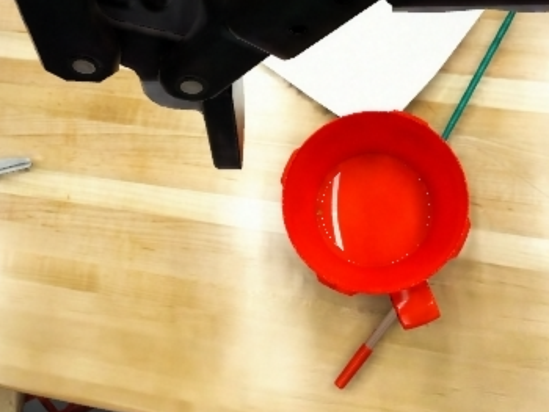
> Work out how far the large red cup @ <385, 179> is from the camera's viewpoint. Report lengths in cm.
52.7 cm
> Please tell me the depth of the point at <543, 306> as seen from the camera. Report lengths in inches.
19.9 in
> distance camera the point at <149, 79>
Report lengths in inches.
4.8 in
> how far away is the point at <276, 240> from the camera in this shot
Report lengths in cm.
54.2 cm
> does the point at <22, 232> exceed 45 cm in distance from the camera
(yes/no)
Yes
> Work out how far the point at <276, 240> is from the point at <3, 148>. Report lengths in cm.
28.1 cm
